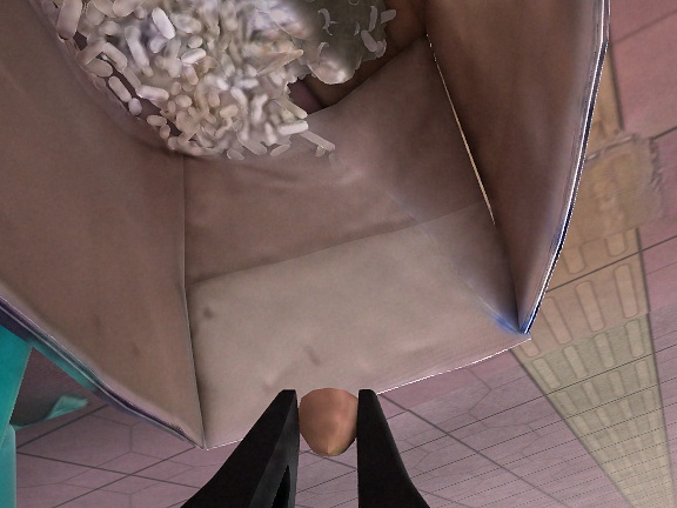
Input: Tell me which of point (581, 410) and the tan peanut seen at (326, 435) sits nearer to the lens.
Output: tan peanut seen at (326, 435)
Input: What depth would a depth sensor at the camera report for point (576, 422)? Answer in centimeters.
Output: 185.8
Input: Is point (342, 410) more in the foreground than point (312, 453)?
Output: Yes.
